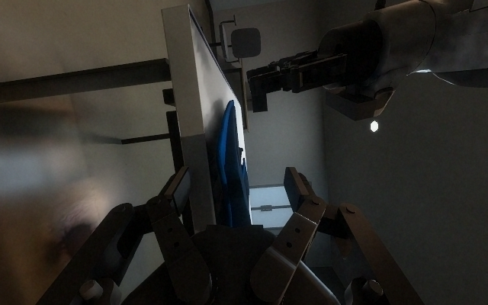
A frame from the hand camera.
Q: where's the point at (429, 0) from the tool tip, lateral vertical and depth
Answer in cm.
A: 21.2 cm to the right, 15.4 cm up and 11.0 cm forward.
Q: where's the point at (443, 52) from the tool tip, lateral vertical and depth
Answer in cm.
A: 23.0 cm to the right, 10.4 cm up and 8.5 cm forward.
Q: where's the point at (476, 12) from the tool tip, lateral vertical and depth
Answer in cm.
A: 22.0 cm to the right, 13.2 cm up and 6.5 cm forward.
